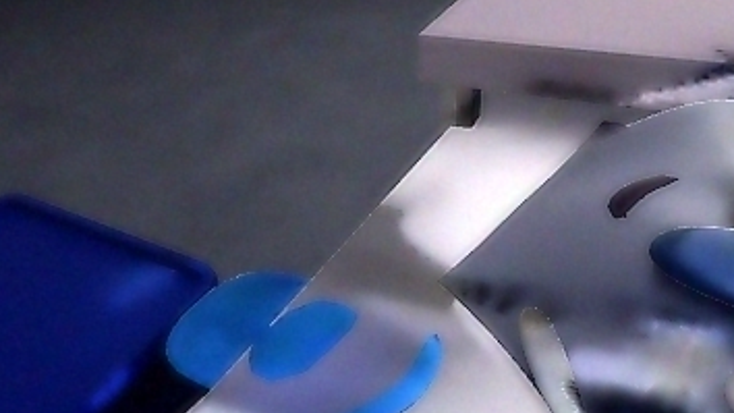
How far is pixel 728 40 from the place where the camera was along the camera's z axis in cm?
97.6

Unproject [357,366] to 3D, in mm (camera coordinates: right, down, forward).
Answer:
(-11, 161, 756)

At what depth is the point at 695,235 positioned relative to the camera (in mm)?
692

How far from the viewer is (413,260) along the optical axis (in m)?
0.889

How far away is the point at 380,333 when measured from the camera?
79.3cm

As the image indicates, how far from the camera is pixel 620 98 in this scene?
100.5 cm

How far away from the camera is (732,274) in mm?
644

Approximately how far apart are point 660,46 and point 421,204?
0.343m

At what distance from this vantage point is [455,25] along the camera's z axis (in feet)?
3.574

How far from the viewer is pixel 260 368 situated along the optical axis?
762 mm

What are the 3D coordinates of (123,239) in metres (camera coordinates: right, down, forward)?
(-0.336, 0.047, 1.031)

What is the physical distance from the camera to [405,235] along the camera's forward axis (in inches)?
36.58

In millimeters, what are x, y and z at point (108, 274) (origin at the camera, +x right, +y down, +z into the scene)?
(-346, 92, 996)
